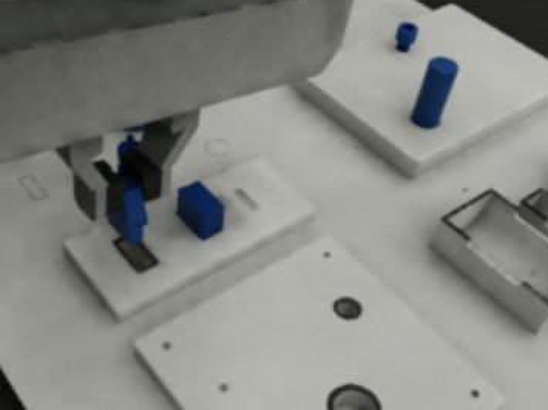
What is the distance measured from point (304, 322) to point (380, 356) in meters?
0.04

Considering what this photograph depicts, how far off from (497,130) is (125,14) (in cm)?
26.1

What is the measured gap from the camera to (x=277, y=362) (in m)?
0.27

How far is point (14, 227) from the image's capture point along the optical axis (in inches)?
12.62

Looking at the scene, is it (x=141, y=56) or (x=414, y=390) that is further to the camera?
(x=414, y=390)

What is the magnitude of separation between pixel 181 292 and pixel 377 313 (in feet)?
0.29

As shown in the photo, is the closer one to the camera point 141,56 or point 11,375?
point 141,56

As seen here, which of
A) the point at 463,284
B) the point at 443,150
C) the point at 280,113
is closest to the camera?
the point at 463,284

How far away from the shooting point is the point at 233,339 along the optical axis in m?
0.28

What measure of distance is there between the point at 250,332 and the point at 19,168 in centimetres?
16.0

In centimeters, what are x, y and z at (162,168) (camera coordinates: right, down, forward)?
(-4.7, -1.5, 28.3)

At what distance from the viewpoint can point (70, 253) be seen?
0.30 meters

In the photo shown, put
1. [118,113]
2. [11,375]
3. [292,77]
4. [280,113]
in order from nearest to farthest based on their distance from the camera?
[118,113]
[11,375]
[292,77]
[280,113]

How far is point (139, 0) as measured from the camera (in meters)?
0.22

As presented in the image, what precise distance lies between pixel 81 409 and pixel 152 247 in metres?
0.08

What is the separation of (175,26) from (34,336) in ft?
0.47

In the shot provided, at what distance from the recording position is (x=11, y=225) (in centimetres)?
32.1

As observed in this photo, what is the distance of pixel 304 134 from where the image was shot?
39.6 centimetres

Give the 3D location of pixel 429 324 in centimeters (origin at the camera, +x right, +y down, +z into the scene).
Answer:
(7.1, 5.5, 30.7)

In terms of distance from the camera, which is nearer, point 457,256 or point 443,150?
point 457,256

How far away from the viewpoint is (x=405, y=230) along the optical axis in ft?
1.14

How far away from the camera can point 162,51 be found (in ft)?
0.78

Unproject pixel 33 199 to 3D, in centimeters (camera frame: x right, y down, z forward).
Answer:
(-12.2, -0.3, 33.5)
